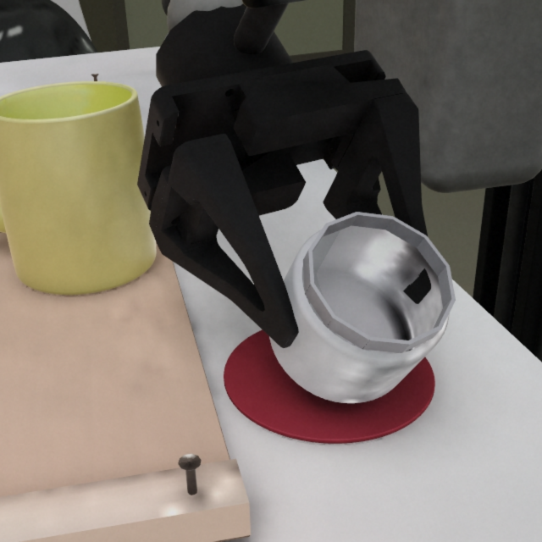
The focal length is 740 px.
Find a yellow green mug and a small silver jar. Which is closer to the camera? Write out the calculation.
Yellow green mug: at (48, 188), depth: about 36.0 cm
Small silver jar: at (362, 336), depth: about 24.9 cm
Compare the depths: 24.9 < 36.0
Closer: small silver jar
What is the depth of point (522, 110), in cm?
48.5
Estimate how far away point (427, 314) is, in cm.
29.2
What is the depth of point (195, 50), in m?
0.314
